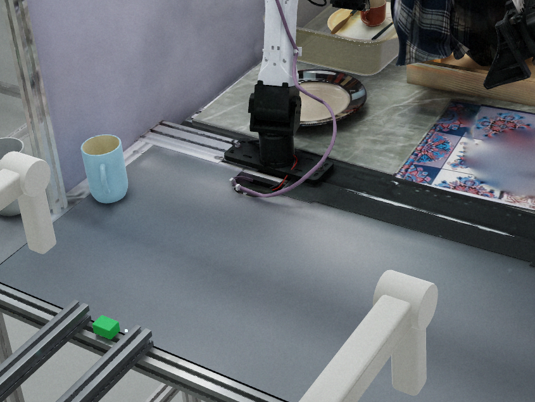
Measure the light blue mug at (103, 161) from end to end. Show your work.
Physical size: about 12.1 cm
Edge pixels: (98, 135), (112, 202)
Size in the image = sqrt((112 - 98)^2 + (202 - 135)^2) = 68 px
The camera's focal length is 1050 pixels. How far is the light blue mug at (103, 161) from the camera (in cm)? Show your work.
Distance from the camera = focal length * physical size / size in the image = 1050 * 12.1 / 68 = 186.8 cm
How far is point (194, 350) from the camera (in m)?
1.519
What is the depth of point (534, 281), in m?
1.566
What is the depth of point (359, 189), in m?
1.826
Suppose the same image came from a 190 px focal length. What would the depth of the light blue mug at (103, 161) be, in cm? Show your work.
Distance from the camera = focal length * physical size / size in the image = 190 * 12.1 / 68 = 33.8 cm
